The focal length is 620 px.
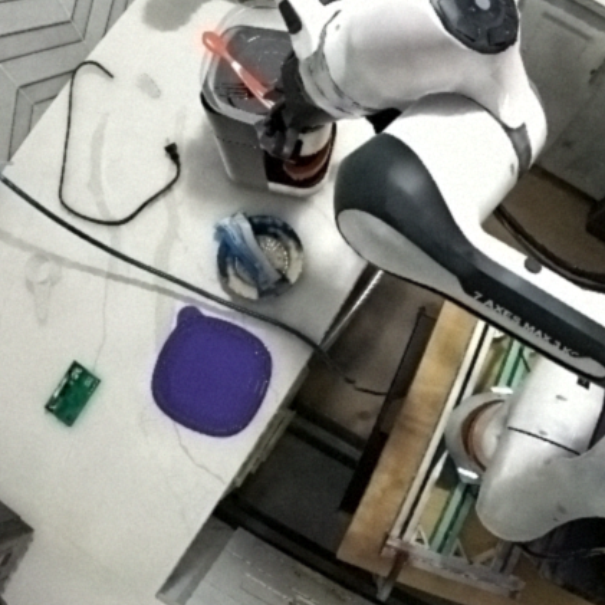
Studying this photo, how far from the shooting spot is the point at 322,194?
0.982m

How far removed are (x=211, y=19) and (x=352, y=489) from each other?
48.79 inches

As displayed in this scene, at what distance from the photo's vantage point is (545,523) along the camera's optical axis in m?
0.664

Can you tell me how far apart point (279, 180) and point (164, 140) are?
226 mm

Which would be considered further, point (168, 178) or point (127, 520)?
point (168, 178)

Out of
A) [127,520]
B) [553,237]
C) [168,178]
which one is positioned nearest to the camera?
[127,520]

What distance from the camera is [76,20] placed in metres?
0.949

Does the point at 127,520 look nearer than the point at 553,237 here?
Yes

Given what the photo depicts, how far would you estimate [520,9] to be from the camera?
1218 millimetres

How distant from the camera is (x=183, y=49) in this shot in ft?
3.396

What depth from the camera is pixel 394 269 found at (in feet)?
1.344

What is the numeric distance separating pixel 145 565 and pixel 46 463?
0.742ft

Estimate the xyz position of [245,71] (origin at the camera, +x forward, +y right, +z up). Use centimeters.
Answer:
(71.1, -7.0, 27.9)

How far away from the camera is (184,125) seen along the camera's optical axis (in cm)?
100.9

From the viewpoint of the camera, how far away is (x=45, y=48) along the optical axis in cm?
91.9

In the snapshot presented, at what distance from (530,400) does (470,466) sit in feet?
0.967

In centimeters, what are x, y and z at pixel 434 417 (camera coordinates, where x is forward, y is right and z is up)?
(110.6, 24.0, -21.2)
